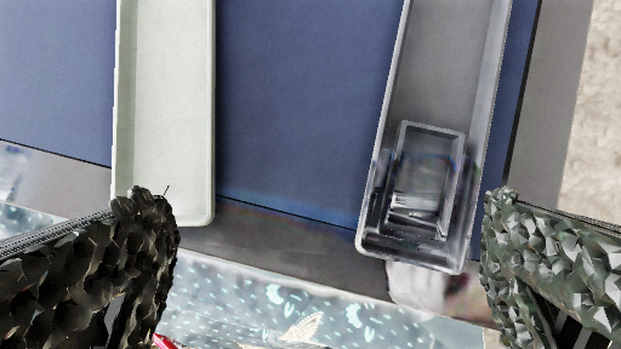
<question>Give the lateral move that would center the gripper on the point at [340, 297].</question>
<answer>Maybe 1.8 cm to the right.</answer>
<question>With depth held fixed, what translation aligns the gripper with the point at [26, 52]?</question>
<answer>14.2 cm to the left and 1.1 cm up should do it.</answer>
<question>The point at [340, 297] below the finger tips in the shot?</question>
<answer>Yes.</answer>
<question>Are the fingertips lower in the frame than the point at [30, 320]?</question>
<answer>No.</answer>
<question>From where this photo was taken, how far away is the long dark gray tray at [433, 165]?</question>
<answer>I'd say 18.2 cm.</answer>
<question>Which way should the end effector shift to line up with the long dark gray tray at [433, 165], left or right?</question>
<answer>The answer is right.</answer>
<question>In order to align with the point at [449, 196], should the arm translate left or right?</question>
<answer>It's right for the point at [449, 196].</answer>
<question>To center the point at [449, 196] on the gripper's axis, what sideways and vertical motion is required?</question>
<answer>To center the point at [449, 196] on the tool axis, the gripper moves 5.7 cm to the right and 4.1 cm down.</answer>
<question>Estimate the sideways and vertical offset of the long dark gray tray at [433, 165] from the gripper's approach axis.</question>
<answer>Aligning the claw with the long dark gray tray at [433, 165] in gripper coordinates takes 5.4 cm to the right and 3.3 cm down.</answer>
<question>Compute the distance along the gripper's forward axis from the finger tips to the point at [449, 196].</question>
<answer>It's 7.8 cm.</answer>
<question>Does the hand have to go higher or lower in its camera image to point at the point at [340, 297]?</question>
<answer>Down, toward the point at [340, 297].</answer>
